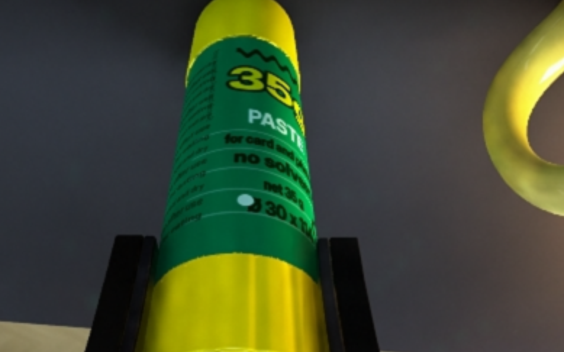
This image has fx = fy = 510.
Is it pixel (84, 319) or the green glue stick seen at (260, 268) that's closer to the camera?
Answer:
The green glue stick seen at (260, 268).
From where the camera sits, does pixel (432, 58) lie nearer than pixel (122, 328)?
Answer:
No.
depth check: pixel (318, 209) vs pixel (137, 262), which is farther
Answer:
Pixel (318, 209).
camera to pixel (241, 323) distance pls
Answer:
67 millimetres.
Distance of pixel (273, 317) from the lens?
Answer:
69 millimetres.
Determine the distance from pixel (122, 328) to the green glue stick seen at (260, 268).
Answer:
22 millimetres.
Now find how far pixel (432, 58) is from pixel (137, 262).
Answer:
123 millimetres.
